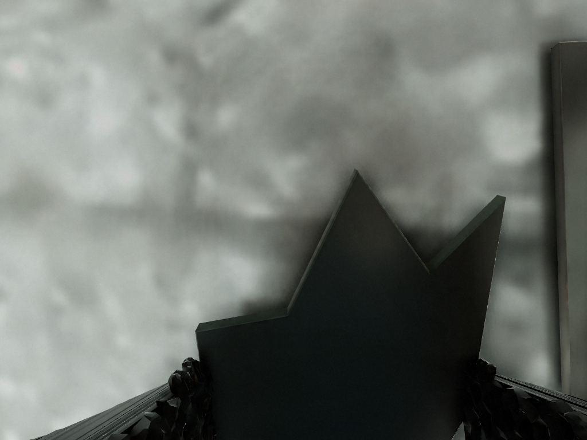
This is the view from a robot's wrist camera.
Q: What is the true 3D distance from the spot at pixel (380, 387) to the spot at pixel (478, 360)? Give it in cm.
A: 1.8
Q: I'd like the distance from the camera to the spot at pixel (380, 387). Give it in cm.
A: 7.1
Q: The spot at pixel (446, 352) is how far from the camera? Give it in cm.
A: 7.0
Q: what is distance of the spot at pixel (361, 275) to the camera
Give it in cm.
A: 6.7
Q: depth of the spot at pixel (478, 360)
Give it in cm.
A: 6.9
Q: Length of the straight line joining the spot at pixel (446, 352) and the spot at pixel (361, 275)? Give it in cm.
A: 2.1
